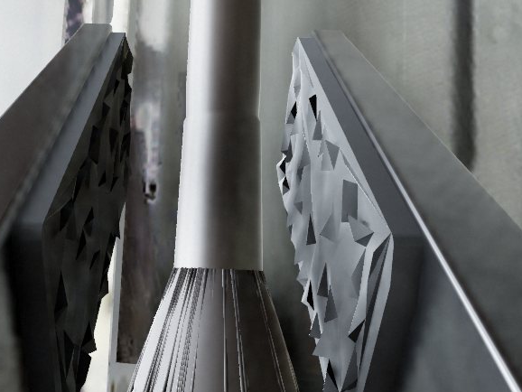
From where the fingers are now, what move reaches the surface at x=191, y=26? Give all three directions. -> 0.3 centimetres to the left, 0.7 centimetres up, 2.0 centimetres forward
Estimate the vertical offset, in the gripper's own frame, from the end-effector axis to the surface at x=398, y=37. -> 0.4 centimetres up
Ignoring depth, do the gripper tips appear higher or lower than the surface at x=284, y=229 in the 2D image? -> higher
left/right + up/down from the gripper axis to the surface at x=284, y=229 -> 1.4 centimetres to the right, 2.7 centimetres down
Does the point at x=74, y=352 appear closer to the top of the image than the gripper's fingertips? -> no
